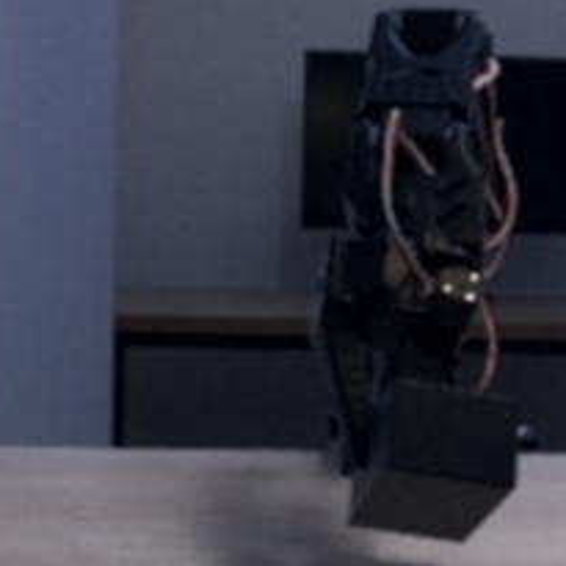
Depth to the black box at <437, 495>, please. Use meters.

0.524

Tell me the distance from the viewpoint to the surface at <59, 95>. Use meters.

1.620

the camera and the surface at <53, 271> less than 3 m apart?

Yes.

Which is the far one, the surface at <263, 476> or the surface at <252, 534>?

surface at <263, 476>

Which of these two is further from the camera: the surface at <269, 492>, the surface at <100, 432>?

surface at <100, 432>

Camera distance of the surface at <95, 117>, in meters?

1.919

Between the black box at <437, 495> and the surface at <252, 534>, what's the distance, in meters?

0.143

